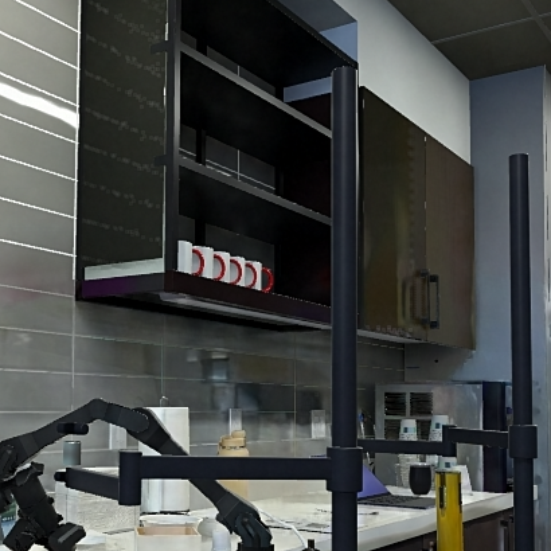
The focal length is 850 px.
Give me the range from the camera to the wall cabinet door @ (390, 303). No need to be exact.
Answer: 3.2m, roughly.
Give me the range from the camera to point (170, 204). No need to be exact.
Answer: 2.1m, roughly.
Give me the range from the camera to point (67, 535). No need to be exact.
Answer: 1.5m, roughly.
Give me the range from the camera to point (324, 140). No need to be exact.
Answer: 2.9m, roughly.
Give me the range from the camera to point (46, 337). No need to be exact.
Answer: 2.1m, roughly.
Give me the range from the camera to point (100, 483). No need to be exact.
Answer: 1.1m, roughly.
